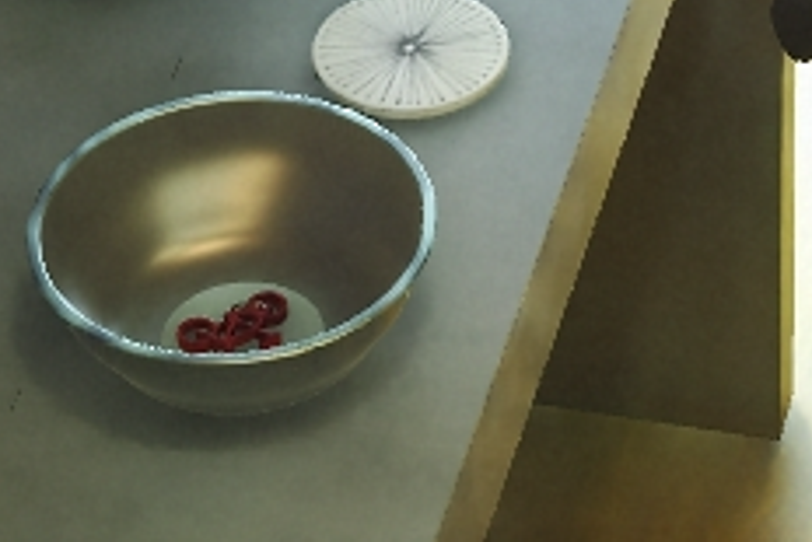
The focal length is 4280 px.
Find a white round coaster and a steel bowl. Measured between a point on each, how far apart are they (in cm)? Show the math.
White round coaster: at (432, 71), depth ≈ 223.6 cm
Steel bowl: at (169, 173), depth ≈ 212.5 cm
Gap in the image plane ≈ 13.7 cm
Depth gap = 223.6 - 212.5 = 11.1 cm
Straight-line distance = √(gap in the image plane² + depth gap²) = √(13.7² + 11.1²) = 17.6 cm
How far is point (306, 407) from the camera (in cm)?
205.5
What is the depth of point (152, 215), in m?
2.12
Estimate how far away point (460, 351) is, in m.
2.08
